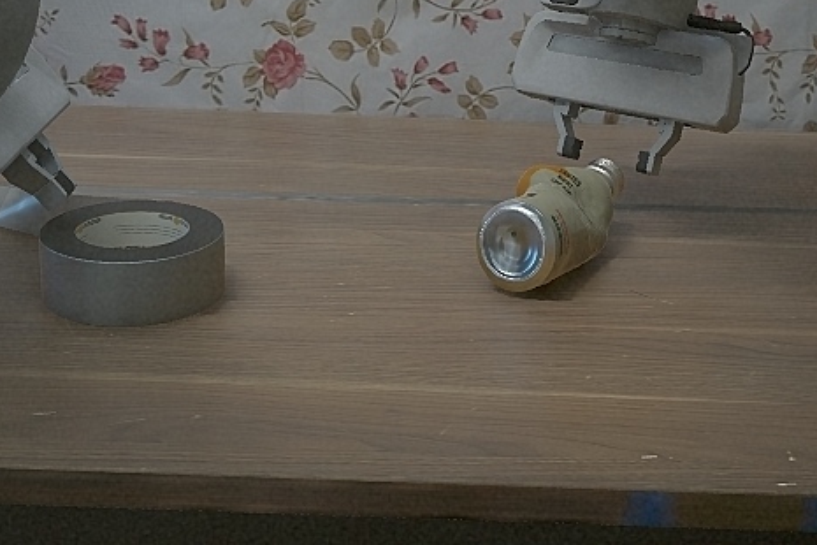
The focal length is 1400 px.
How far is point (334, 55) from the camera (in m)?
1.490
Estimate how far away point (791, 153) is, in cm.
142.8
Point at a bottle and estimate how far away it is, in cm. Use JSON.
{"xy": [545, 231], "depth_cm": 102.8}
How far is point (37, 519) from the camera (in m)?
2.275
